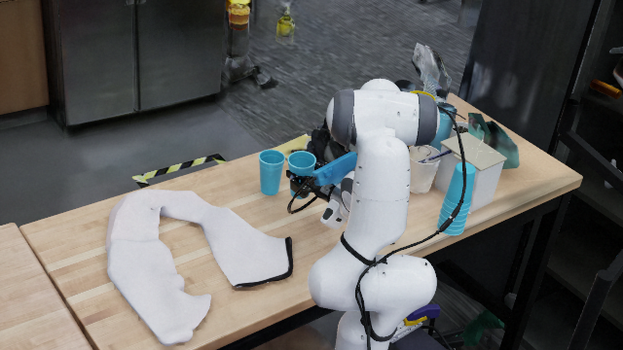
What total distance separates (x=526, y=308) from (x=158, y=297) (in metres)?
1.461

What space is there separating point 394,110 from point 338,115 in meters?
0.106

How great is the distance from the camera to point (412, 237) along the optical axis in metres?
2.211

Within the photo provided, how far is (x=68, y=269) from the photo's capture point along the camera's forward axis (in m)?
1.980

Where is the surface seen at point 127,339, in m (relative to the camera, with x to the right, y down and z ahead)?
(-0.411, 0.368, 1.814)

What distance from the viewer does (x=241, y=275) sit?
2017 mm

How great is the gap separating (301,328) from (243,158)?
1.738 feet

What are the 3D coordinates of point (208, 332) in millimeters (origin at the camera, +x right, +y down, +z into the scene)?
(-234, 360, 1854)

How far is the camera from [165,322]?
185.6 centimetres

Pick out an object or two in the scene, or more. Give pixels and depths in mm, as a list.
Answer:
- light blue cup [302,159]: 2182 mm
- white cloth [136,271]: 1948 mm

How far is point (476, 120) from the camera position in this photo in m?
2.495

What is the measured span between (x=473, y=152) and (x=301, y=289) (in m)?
0.670

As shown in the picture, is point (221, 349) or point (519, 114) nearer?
point (221, 349)

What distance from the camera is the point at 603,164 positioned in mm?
1544

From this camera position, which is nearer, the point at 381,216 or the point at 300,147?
the point at 381,216

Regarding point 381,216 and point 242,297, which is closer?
point 381,216

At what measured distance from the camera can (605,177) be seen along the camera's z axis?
154.8 cm

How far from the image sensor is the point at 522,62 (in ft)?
9.512
